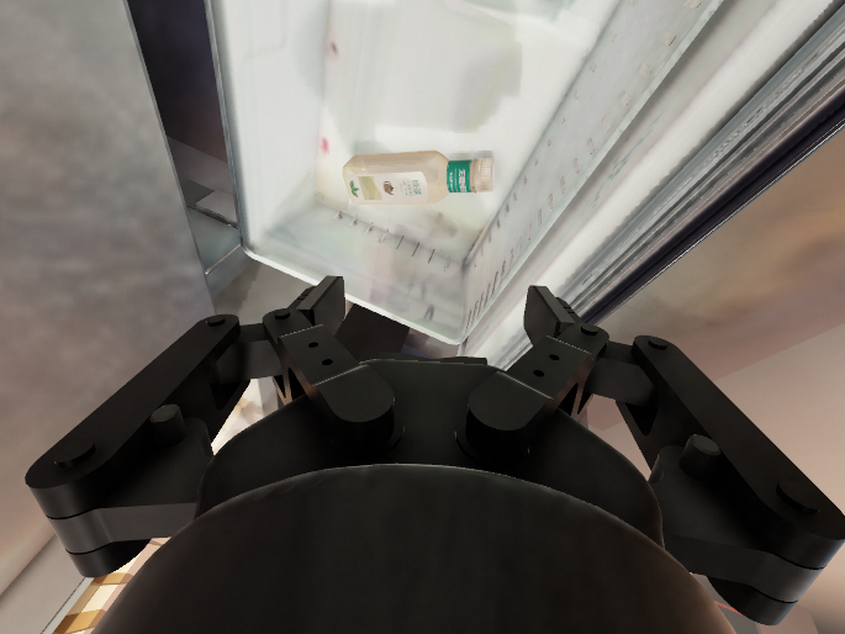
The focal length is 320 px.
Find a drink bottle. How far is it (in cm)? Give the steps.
Pixel: (429, 181)
Edge pixels: (343, 177), (474, 177)
Size in pixels = 474 - 343 = 131 px
Actual size ≈ 17.4 cm
Depth = focal length · actual size / size in pixels = 320 · 17.4 / 131 = 42.5 cm
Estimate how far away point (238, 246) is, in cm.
48.2
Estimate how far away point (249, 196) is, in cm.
40.2
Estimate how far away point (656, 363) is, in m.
0.089
